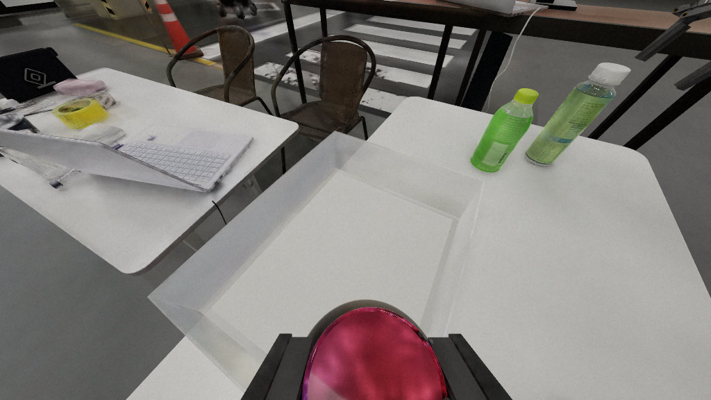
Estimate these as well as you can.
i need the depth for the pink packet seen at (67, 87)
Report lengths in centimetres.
approx. 84.9 centimeters
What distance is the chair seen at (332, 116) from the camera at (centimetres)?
approx. 131.9 centimeters
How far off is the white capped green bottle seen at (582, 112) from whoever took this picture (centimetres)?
approx. 36.4 centimeters
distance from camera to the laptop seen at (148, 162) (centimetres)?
approx. 60.0 centimeters
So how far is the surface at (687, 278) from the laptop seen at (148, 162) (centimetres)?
approx. 112.5 centimeters
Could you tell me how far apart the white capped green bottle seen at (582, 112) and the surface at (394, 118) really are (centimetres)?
approx. 36.3 centimeters
